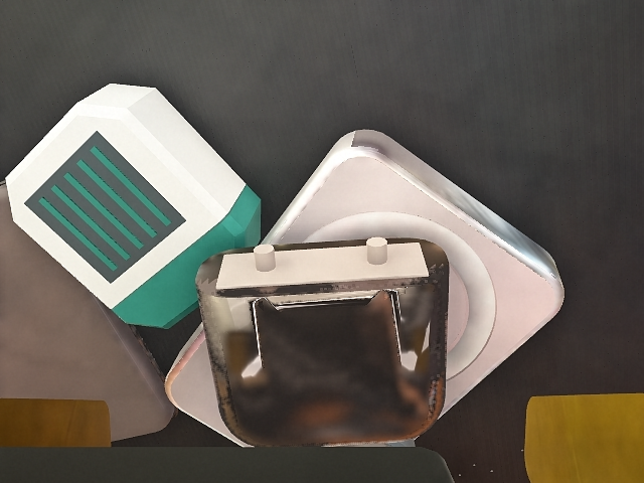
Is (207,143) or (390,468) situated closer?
(390,468)

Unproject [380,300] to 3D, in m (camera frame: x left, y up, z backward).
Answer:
(-0.012, -0.012, -0.130)

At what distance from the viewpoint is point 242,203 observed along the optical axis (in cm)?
15.5

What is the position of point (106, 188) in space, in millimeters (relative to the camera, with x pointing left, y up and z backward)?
(49, 12, -146)

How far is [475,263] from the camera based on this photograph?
0.150 metres

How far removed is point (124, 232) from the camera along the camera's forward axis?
15.1 cm

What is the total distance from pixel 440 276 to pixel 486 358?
1.68 inches

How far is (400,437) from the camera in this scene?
149 millimetres

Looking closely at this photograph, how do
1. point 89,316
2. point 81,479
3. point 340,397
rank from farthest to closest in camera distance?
point 89,316
point 340,397
point 81,479

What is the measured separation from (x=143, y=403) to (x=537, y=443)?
0.124m

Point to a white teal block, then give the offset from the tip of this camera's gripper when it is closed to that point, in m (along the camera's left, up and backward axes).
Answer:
(118, 180), offset (0.046, 0.051, -0.023)

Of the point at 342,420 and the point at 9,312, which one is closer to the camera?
the point at 342,420

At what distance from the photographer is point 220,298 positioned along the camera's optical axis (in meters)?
0.130

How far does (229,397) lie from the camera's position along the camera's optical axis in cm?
14.3

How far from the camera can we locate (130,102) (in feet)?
0.469

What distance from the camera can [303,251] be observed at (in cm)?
14.4

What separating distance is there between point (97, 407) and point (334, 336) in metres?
0.048

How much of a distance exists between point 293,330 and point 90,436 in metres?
0.043
